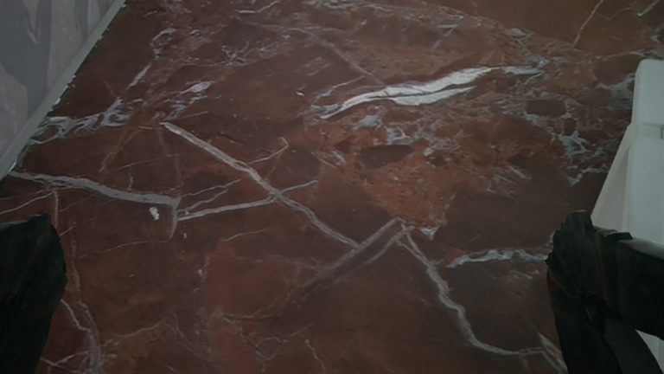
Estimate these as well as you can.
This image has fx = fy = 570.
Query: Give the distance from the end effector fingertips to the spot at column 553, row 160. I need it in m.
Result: 0.210 m, roughly.
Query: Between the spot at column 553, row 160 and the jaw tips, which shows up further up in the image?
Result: In the image, the spot at column 553, row 160 appears further up.
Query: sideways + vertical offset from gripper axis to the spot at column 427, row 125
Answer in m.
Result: It's 0.057 m to the right and 0.055 m down.
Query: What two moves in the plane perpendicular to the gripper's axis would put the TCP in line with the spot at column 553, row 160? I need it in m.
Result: Aligning the claw with the spot at column 553, row 160 in the gripper's frame takes 0.115 m to the right and 0.061 m down.
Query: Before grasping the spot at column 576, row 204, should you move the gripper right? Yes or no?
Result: yes
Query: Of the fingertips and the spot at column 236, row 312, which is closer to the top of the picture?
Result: The fingertips are closer to the top edge than the spot at column 236, row 312.
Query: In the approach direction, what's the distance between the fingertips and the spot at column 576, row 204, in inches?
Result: Roughly 5.5 in ahead of the tips.
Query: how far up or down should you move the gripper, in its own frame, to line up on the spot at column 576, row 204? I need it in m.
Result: In the tool frame, the vertical correction needed to align with the spot at column 576, row 204 is 0.072 m down.
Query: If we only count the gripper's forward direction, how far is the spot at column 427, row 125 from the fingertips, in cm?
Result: That'd be 19.4 cm.
